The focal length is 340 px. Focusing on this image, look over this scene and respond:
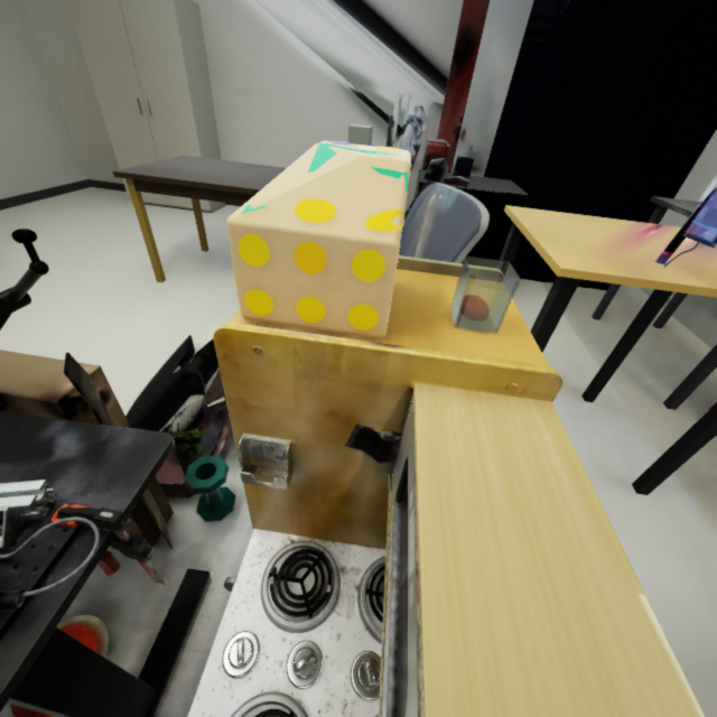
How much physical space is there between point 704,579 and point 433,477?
5.305 feet

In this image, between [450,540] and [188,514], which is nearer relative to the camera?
[450,540]

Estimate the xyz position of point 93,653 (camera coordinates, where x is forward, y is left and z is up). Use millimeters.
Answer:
(593, 468, -521)

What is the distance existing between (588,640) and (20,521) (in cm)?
67.1

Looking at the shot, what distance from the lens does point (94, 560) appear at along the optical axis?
464 mm

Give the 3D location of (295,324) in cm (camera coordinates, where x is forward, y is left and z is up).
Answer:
(40.2, 7.6, 4.1)

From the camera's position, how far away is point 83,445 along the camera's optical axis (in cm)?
59.6

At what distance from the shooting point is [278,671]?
0.488m

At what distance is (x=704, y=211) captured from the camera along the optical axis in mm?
827

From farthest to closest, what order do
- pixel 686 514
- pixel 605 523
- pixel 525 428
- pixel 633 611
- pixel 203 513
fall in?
1. pixel 686 514
2. pixel 203 513
3. pixel 525 428
4. pixel 605 523
5. pixel 633 611

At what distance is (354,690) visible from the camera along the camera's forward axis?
478mm

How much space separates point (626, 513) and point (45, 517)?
5.962 ft

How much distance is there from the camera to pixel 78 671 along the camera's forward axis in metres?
0.563

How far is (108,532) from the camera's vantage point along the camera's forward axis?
48.7 cm

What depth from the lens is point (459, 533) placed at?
0.248 meters

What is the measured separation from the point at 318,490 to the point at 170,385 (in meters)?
1.245

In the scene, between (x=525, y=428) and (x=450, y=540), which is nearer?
(x=450, y=540)
